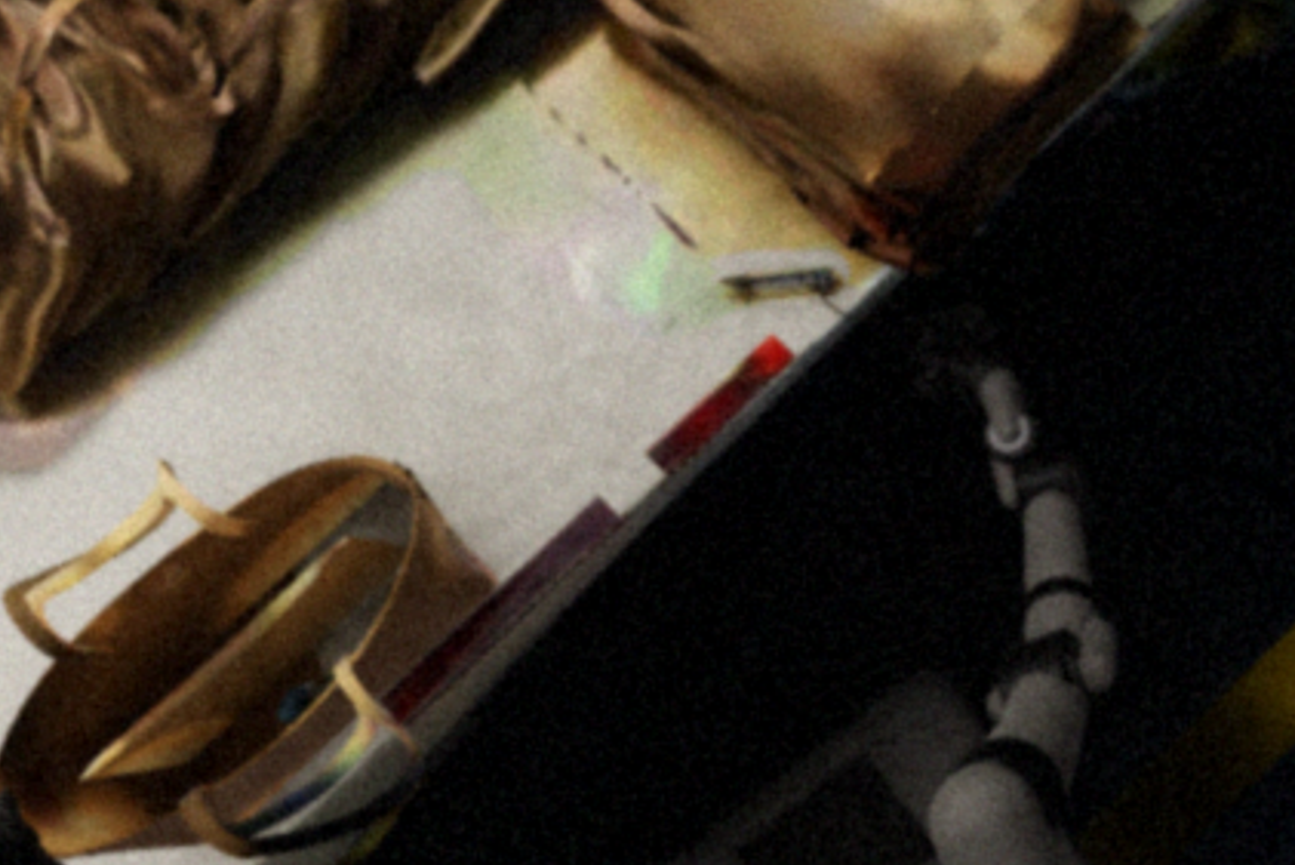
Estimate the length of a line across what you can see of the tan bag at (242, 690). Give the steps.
Actual size ≈ 28.0 cm
Endpoints: (240, 498), (245, 858)
Size in pixels = √((245 - 240)² + (858 - 498)²) = 360 px
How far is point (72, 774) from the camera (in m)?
1.684
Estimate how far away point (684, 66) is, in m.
1.805
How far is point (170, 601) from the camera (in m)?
1.675
